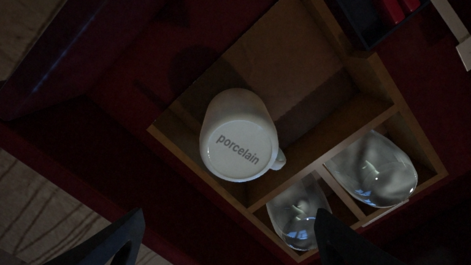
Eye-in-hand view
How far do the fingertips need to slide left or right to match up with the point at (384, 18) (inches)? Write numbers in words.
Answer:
Right six inches.
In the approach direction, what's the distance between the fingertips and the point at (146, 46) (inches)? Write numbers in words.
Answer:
Seven inches.
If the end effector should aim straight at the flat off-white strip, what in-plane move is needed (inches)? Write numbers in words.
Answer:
Right nine inches / up four inches.
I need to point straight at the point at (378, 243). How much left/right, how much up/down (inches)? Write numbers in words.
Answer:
Right ten inches / down ten inches.
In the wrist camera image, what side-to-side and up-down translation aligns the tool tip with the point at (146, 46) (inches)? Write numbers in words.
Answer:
Left four inches / up three inches.
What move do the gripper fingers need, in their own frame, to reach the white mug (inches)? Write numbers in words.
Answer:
Right zero inches / up zero inches / forward three inches.
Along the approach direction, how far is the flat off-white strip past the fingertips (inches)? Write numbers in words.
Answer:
Six inches.
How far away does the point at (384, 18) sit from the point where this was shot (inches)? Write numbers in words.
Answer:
Nine inches.
